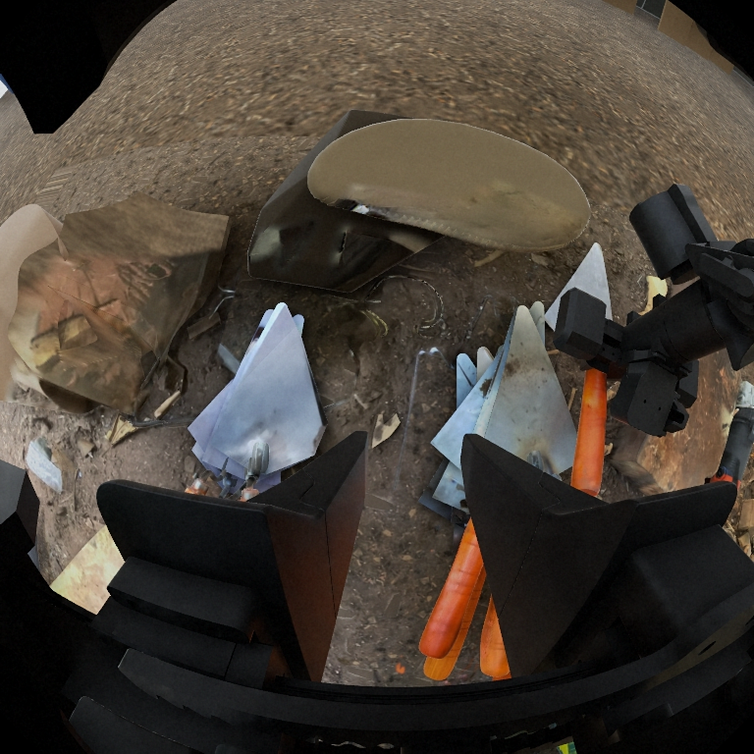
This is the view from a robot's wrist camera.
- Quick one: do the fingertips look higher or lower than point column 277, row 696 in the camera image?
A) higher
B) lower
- A
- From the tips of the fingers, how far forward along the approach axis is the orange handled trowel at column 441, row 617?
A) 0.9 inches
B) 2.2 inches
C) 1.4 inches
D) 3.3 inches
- D
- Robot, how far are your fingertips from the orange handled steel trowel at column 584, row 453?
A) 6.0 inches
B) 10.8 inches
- B
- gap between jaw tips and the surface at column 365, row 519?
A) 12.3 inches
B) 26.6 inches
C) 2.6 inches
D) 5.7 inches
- A
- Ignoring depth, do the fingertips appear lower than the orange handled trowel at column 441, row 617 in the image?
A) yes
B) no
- B
